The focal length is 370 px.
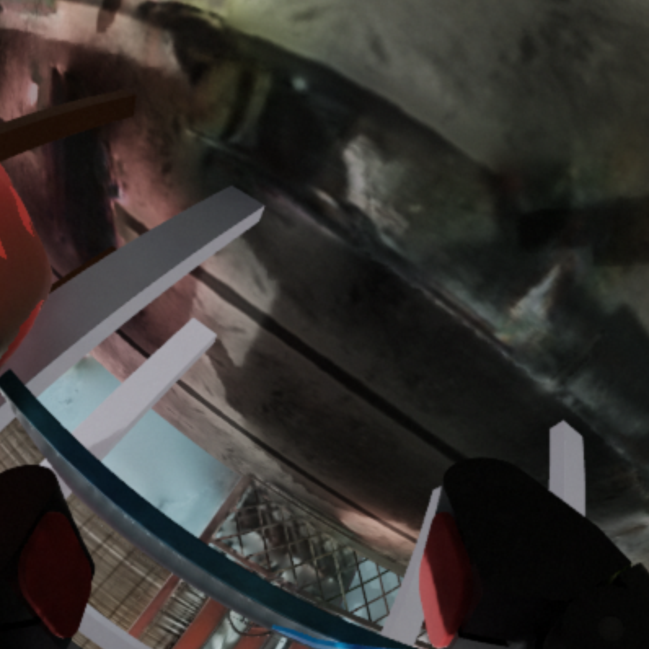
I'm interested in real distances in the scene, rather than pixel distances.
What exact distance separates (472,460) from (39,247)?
0.363 metres

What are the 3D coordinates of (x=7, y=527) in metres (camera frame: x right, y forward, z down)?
(-0.075, 0.056, 0.052)

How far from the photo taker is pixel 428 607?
7.7 cm

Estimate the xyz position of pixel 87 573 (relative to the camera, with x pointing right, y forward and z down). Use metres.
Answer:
(-0.068, 0.077, 0.077)

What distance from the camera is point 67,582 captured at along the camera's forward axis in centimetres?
6.5

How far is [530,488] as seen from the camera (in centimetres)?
8.1

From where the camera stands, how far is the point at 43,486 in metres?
0.075

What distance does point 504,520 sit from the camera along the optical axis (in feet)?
0.234

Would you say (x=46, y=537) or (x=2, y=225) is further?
(x=2, y=225)

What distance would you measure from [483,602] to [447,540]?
0.019 m

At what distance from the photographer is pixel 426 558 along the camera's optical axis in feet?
0.282

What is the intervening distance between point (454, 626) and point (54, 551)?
0.098 m

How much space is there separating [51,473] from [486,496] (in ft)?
0.395

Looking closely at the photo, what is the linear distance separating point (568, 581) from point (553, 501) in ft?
0.086

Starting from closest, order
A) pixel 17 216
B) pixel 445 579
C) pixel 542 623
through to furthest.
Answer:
pixel 542 623, pixel 445 579, pixel 17 216

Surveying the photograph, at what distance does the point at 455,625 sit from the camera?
0.196 ft

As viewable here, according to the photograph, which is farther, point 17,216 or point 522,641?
point 17,216

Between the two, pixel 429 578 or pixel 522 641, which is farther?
pixel 429 578

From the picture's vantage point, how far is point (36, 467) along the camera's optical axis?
3.25 inches

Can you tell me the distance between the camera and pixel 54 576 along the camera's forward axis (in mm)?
60

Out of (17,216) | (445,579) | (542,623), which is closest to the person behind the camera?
(542,623)

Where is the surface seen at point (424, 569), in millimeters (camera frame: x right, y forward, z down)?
(30, 86, 68)
